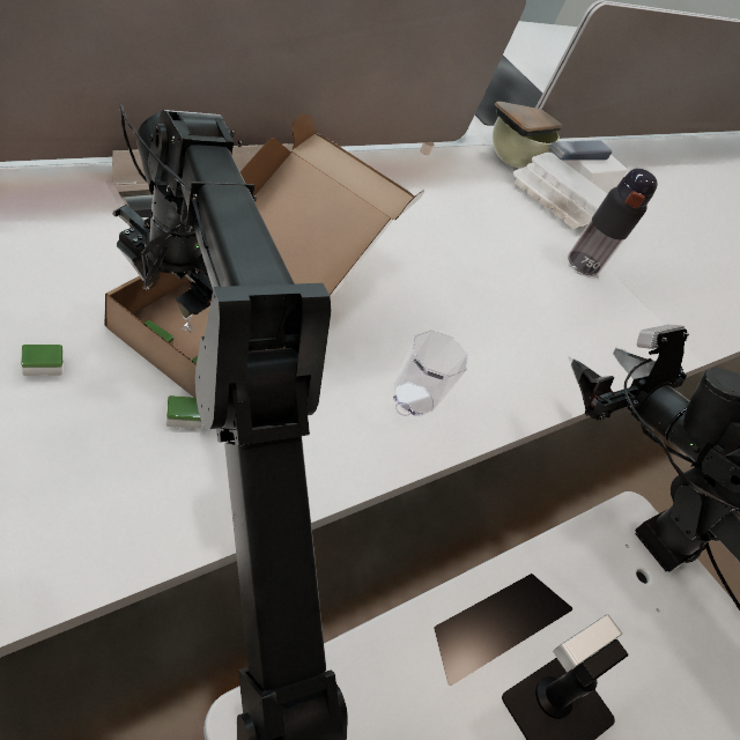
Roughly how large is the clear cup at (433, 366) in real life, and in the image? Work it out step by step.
Physical size ≈ 12.0 cm
Opposite edges: (412, 415), (448, 335)
Size in pixels = √((448 - 412)² + (415 - 335)²) = 88 px
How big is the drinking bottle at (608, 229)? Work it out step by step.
Physical size ≈ 22.1 cm
Opposite edges: (580, 272), (647, 171)
Size in pixels = √((647 - 580)² + (272 - 171)²) = 121 px
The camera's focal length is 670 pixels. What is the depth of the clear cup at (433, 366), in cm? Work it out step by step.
Depth = focal length × physical size / size in pixels = 670 × 12.0 / 88 = 91.4 cm
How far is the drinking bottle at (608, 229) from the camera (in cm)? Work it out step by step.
Depth = focal length × physical size / size in pixels = 670 × 22.1 / 121 = 122.4 cm
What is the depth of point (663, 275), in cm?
142.7
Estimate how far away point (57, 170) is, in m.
1.05
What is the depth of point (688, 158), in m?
1.93
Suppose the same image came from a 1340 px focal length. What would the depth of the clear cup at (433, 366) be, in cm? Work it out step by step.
Depth = focal length × physical size / size in pixels = 1340 × 12.0 / 88 = 182.7 cm
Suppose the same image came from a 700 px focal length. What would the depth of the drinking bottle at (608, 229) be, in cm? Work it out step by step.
Depth = focal length × physical size / size in pixels = 700 × 22.1 / 121 = 127.9 cm
